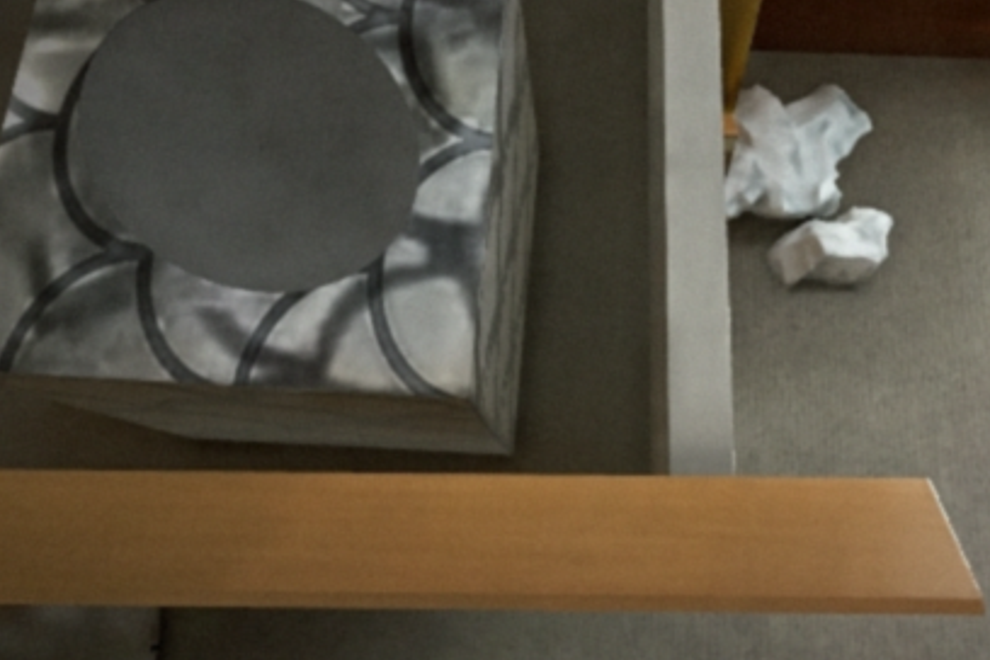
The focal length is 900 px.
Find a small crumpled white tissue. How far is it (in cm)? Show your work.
Position in the image: (831, 255)
Opposite edges: (767, 251), (885, 243)
Span in pixels = √((885 − 767)² + (251 − 243)²) = 118 px
True span ≈ 11.1 cm
Distance from the camera = focal length × true span ÷ span in pixels = 900 × 11.1 ÷ 118 = 84.7 cm
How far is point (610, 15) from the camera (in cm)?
34.7
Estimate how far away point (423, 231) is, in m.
0.19
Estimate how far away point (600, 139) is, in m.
0.33
